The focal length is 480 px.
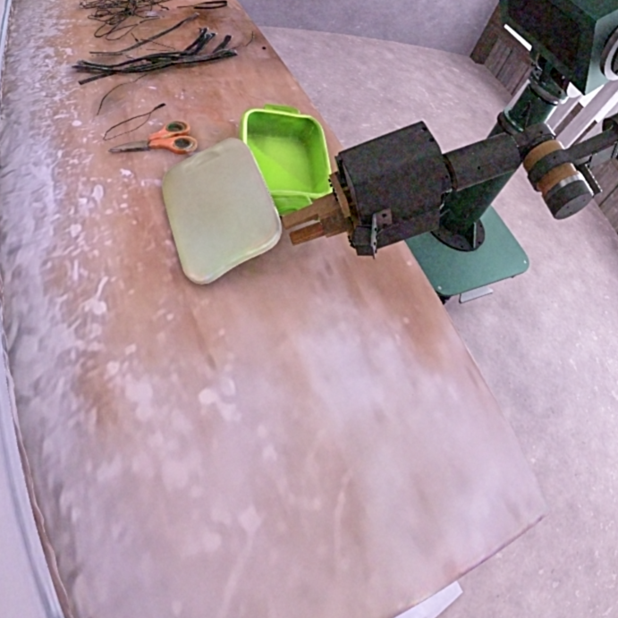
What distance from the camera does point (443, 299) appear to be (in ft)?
5.057

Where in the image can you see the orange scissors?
(168, 139)

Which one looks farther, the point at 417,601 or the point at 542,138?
the point at 542,138

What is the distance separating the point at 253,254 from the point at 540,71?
1.076 meters

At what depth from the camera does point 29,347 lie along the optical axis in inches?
15.80

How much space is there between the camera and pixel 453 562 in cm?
41.0

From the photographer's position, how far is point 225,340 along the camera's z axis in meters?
0.469

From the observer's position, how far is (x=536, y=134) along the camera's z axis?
43.9 cm

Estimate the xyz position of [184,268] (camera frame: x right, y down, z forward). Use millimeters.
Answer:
(-130, -42, 487)

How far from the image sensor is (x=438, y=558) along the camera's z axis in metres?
0.409

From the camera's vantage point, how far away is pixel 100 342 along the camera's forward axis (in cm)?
42.7

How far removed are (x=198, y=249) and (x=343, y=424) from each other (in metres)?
0.234

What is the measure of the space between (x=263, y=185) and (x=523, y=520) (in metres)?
0.468

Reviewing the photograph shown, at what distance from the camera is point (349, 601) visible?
14.50 inches

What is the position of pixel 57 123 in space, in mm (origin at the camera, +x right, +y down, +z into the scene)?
(-344, -251, 555)

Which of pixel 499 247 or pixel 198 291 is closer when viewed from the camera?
pixel 198 291

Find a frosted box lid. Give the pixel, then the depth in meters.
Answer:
[215, 194], 0.512 meters

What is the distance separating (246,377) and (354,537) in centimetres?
18.3

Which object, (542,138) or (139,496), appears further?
(542,138)
